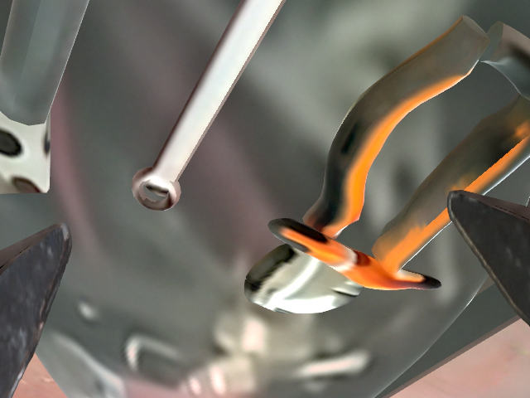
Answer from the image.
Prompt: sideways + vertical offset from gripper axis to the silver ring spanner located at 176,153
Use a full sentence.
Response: The alignment correction needed for the silver ring spanner located at 176,153 in the tool frame is 33 millimeters to the left and 18 millimeters down.

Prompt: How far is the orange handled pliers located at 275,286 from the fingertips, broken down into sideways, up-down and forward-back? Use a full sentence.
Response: To land the fingertips on the orange handled pliers located at 275,286, translate the gripper 17 millimeters to the right, 101 millimeters down and 114 millimeters forward.

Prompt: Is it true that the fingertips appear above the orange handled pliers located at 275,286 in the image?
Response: Yes.

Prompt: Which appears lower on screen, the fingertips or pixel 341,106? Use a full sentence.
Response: In the photo, the fingertips appear lower than pixel 341,106.

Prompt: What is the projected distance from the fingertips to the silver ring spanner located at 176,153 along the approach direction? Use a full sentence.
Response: Counting only the direction the gripper points, the silver ring spanner located at 176,153 is ahead of the jaw tips by 103 millimeters.

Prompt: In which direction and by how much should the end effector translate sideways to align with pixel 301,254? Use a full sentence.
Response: Measured sideways from the fingers, the position of pixel 301,254 is 28 millimeters to the right.

